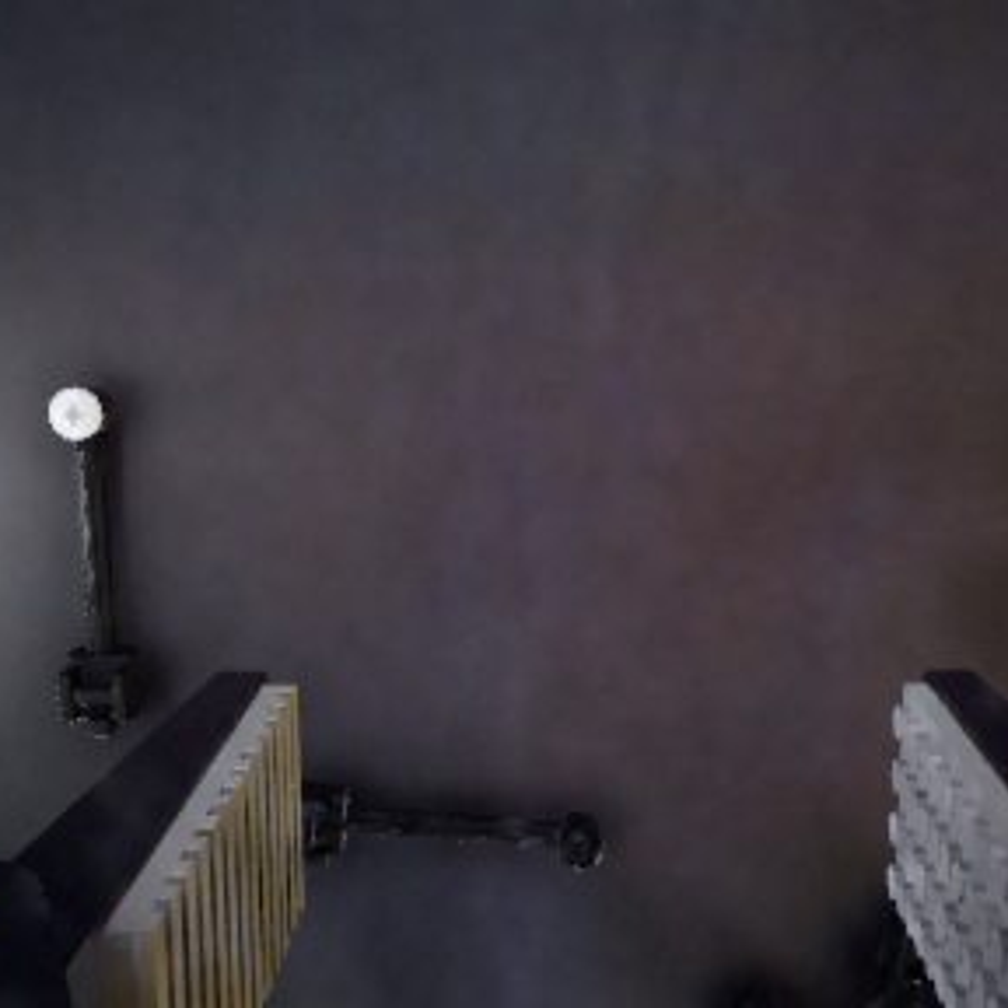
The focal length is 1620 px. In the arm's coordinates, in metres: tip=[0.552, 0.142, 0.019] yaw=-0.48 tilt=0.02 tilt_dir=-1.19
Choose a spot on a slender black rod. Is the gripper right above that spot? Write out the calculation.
Slender black rod: pixel (99, 687)
Spot straight below the gripper: (577, 579)
Error right in the picture: about -0.067 m
Error up in the picture: about -0.014 m
Picture right, in the arm's axes = (cos(yaw), sin(yaw)) = (cos(-0.48), sin(-0.48)) = (0.887, -0.462)
Picture up, in the arm's axes = (-sin(yaw), cos(yaw)) = (0.462, 0.887)
Move = error right * picture right + error up * picture up = -0.067 * (0.887, -0.462) + (-0.014) * (0.462, 0.887) = (-0.066, 0.019) m
Goal = tip + move = (0.552, 0.142) + (-0.066, 0.019) = (0.486, 0.161) m
Distance to move = sqrt((-0.066)^2 + 0.019^2) = 0.069 m
Lined up (within 0.02 m)? 0.069 >= 0.02, so no
